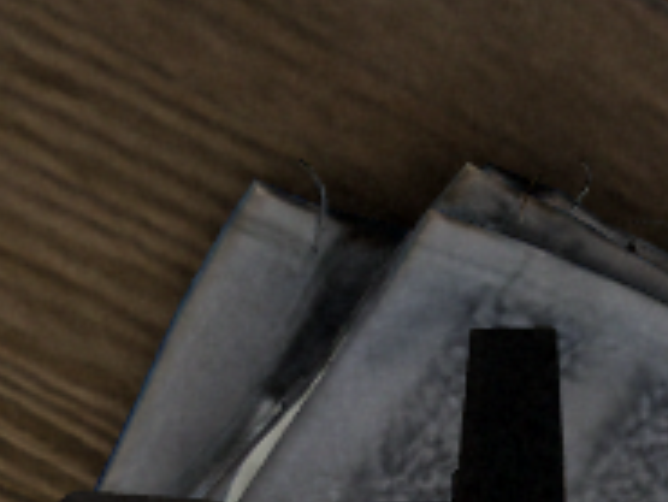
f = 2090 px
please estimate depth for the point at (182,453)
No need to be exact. From where the picture was taken, the point at (182,453) is about 29 cm away.
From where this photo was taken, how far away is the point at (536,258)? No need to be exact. As far as I can tell, the point at (536,258) is 26 cm from the camera.
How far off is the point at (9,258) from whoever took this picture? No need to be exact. The z-distance from the camera to the point at (9,258) is 29 cm.
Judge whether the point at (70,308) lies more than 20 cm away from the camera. Yes
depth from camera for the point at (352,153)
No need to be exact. The estimated depth of the point at (352,153) from the camera is 28 cm.
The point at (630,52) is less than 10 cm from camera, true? No
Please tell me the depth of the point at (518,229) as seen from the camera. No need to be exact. From the lens, the point at (518,229) is about 27 cm away.
